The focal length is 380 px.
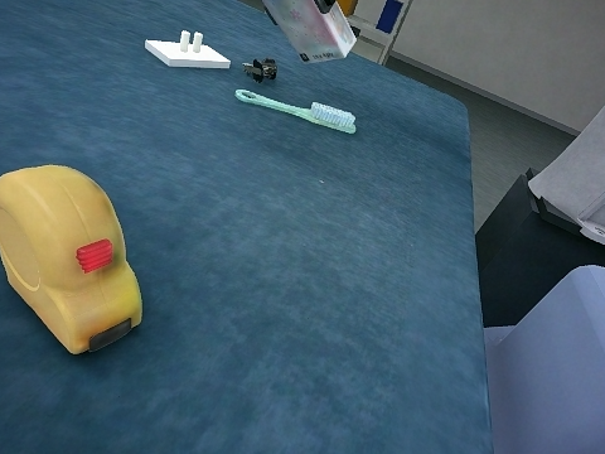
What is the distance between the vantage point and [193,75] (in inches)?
19.64

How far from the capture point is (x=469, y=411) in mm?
223

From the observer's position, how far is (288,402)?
0.629 ft

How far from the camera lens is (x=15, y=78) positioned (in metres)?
0.350

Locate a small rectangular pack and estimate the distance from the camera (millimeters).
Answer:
(296, 23), 326 millimeters

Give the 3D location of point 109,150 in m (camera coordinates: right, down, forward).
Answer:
(-0.155, -0.061, 0.310)

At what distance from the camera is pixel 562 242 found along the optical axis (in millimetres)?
524

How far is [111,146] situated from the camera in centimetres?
31.5

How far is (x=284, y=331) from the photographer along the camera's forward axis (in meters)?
0.226

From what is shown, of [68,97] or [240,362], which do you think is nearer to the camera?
[240,362]

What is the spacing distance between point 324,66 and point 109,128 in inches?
21.04

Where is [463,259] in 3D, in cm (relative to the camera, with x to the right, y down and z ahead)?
(14.9, 3.0, 35.5)

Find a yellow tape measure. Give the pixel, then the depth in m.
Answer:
(88, 265), 0.161 m

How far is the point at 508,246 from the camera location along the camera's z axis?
1.817ft

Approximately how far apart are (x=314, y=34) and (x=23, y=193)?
261 mm

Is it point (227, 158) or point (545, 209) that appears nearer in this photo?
point (227, 158)

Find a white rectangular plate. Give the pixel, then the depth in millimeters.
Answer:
(165, 51), 505 millimeters

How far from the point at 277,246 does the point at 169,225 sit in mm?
77

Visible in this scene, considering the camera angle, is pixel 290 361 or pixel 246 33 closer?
pixel 290 361
